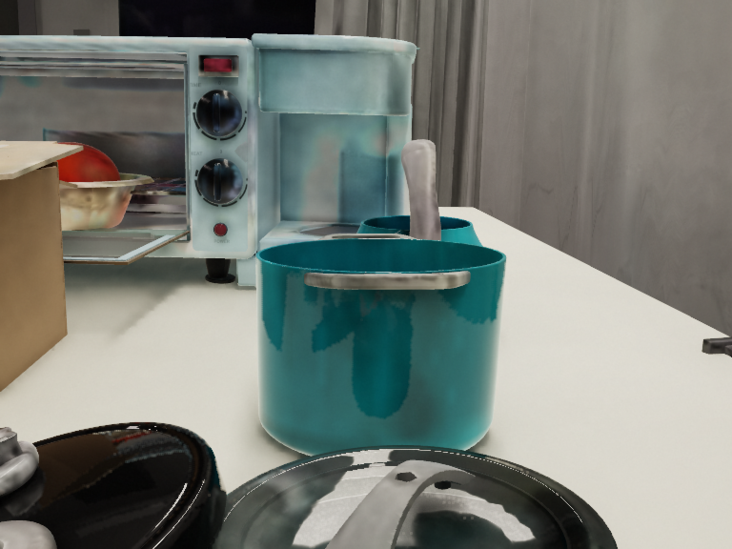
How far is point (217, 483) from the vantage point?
0.717ft

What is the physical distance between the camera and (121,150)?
2.667 feet

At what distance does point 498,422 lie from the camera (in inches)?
14.99

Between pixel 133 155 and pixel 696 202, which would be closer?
pixel 133 155

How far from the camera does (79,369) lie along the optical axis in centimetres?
44.6

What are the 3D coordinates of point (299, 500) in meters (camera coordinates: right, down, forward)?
(-0.020, 0.068, 0.236)

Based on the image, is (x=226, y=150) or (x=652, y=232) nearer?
(x=226, y=150)

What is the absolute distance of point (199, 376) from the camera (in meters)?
0.439

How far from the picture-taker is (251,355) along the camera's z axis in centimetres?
47.9

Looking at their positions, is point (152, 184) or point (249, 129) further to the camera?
point (152, 184)

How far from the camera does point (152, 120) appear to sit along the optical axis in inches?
31.74

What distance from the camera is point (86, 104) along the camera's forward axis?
80.5cm

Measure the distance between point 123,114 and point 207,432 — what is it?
534 millimetres

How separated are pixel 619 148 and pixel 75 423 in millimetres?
1187

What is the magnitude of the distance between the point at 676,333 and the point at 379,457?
0.370 metres

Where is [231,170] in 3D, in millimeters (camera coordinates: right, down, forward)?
(-108, -84, 631)

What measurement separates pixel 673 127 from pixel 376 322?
0.977 m
